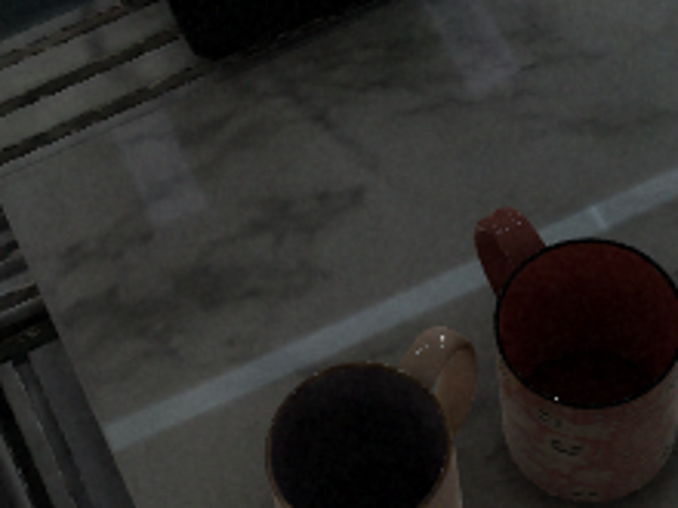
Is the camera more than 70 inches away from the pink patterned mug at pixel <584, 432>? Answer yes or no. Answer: no
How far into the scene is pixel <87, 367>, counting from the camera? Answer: Around 44.4 inches.
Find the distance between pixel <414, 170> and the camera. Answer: Close to 45.9 inches.
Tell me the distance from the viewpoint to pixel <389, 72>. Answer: Pixel <389, 72> sits about 47.1 inches away.
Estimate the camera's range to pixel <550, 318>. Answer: 41.4 inches.
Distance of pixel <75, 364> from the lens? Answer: 44.4 inches or so.
